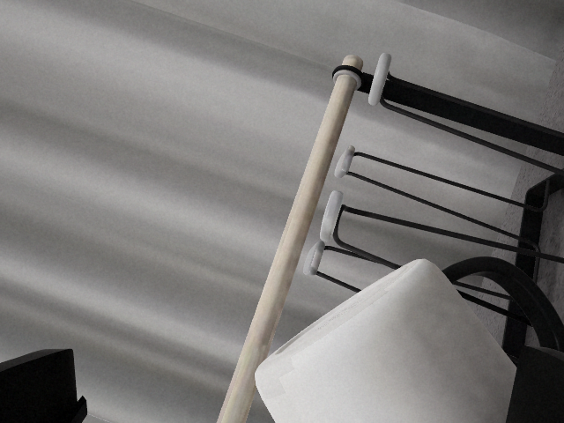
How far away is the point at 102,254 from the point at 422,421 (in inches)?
16.00

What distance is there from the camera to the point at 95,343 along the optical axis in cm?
45.3

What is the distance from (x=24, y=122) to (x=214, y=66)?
217 mm

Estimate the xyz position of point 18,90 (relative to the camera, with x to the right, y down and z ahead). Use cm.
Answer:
(-29.5, -13.6, 48.2)

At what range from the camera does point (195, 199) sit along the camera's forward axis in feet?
1.423

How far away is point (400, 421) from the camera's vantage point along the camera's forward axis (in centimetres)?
12.6

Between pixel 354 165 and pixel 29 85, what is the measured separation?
0.366 metres

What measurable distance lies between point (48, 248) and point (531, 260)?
445 millimetres

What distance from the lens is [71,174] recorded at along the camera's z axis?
43.2cm

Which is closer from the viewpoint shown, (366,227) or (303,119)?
(303,119)

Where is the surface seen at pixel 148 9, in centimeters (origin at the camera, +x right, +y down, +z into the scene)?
(-13.5, -20.4, 43.3)

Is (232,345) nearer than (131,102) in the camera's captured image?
Yes

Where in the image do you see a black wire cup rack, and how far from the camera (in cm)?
[236,405], 20.3 cm

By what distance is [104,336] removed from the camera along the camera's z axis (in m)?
0.453

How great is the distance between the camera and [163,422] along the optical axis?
409 mm

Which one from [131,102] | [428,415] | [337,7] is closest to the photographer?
[428,415]

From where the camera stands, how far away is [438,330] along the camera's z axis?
5.36 inches

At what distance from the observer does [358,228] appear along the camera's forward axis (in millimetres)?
468
